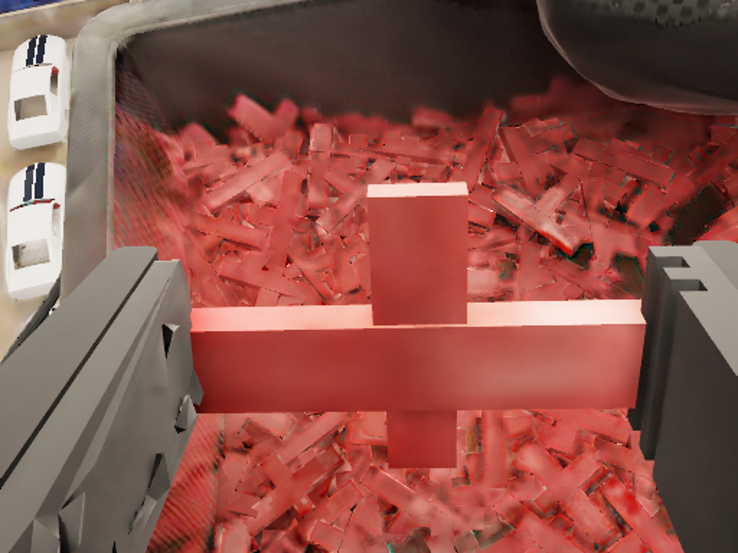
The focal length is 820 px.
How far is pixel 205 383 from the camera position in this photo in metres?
0.069

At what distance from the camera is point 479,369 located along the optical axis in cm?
6.7

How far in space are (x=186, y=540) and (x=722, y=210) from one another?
0.248 metres

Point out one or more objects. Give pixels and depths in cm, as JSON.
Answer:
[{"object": "toy car", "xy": [48, 52], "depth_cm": 79.0}]

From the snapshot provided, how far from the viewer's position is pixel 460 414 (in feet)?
1.012

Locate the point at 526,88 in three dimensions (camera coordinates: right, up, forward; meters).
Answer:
(0.069, 0.082, 0.358)

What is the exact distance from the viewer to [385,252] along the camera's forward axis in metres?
0.064

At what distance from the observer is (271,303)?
12.78 inches

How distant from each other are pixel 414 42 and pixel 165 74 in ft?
0.333

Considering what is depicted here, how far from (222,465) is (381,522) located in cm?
6.2

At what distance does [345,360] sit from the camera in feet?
0.222

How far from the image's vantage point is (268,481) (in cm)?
30.4

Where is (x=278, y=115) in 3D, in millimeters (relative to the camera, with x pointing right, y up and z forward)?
(-39, 69, 354)

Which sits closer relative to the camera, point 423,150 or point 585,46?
point 585,46

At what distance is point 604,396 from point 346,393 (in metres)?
0.021

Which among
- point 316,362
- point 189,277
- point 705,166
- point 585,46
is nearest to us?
point 316,362

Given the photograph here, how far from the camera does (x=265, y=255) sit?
33.3 centimetres

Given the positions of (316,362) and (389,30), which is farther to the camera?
(389,30)
